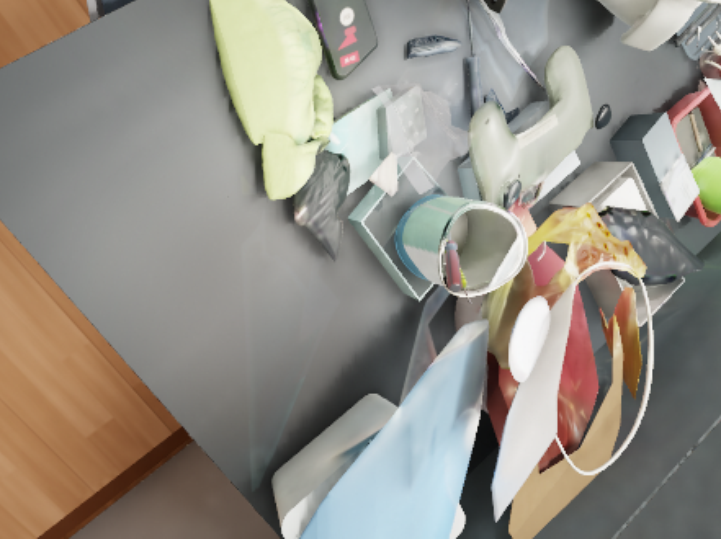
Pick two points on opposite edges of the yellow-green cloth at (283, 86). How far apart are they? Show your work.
Actual size ≈ 9.5 cm
Endpoints: (232, 99), (322, 77)
Size in pixels = √((322 - 232)² + (99 - 77)²) = 93 px
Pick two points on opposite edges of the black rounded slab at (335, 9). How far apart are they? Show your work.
Actual size ≈ 5.8 cm
Endpoints: (312, 17), (364, 0)
Size in pixels = √((364 - 312)² + (17 - 0)²) = 55 px
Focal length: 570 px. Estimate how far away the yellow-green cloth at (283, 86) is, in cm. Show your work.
Depth = focal length · actual size / size in pixels = 570 · 9.5 / 93 = 58.2 cm
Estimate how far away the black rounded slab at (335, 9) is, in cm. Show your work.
Depth = focal length · actual size / size in pixels = 570 · 5.8 / 55 = 60.1 cm
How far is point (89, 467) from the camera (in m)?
1.225
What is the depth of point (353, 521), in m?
0.545
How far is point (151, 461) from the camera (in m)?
1.227
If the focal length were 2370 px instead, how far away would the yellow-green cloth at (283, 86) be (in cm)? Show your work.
Depth = focal length · actual size / size in pixels = 2370 · 9.5 / 93 = 242.1 cm
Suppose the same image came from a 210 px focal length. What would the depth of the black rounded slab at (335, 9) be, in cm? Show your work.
Depth = focal length · actual size / size in pixels = 210 · 5.8 / 55 = 22.1 cm
